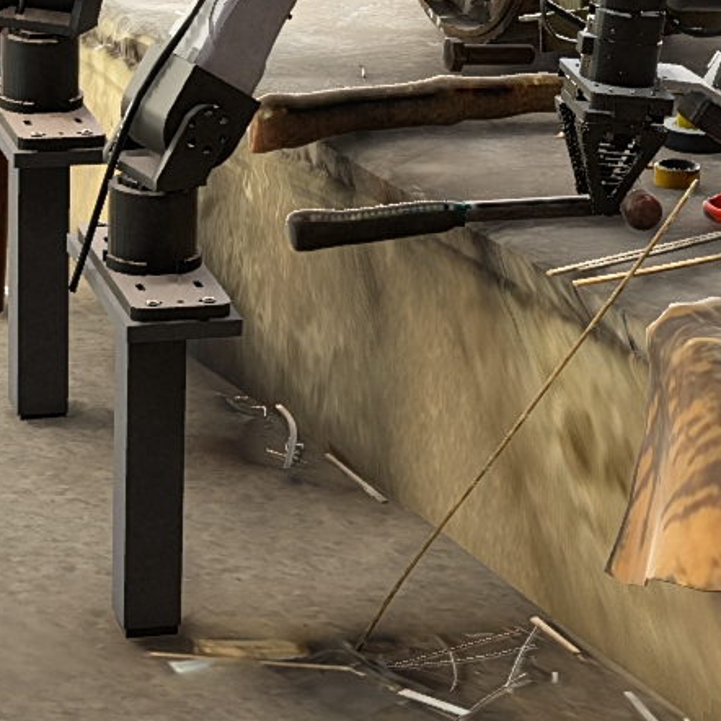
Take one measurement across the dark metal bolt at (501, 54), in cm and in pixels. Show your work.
Physical size ≈ 8.2 cm
Edge pixels: (442, 54), (534, 54)
Size in the image = 534 − 442 = 92 px
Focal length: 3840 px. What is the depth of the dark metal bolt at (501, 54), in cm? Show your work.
Distance from the camera = focal length × physical size ÷ size in the image = 3840 × 8.2 ÷ 92 = 342.3 cm
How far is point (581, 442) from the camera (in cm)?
274.5
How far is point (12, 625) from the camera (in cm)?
275.3
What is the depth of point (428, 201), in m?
2.856
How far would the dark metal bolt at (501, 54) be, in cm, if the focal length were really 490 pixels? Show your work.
Distance from the camera = focal length × physical size ÷ size in the image = 490 × 8.2 ÷ 92 = 43.7 cm
